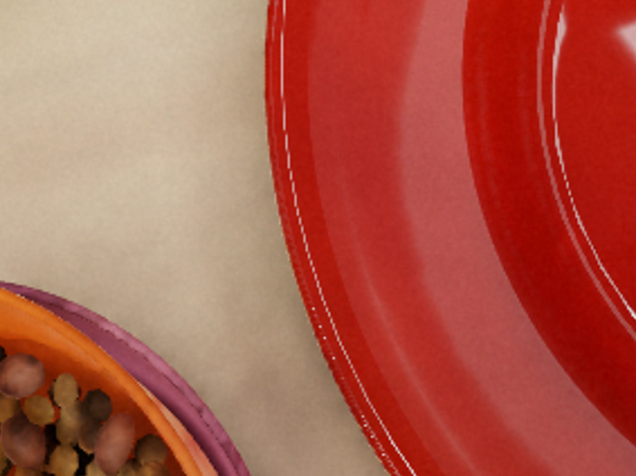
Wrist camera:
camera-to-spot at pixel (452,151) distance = 7in
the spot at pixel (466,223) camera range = 7in
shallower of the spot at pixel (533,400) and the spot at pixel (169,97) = the spot at pixel (533,400)
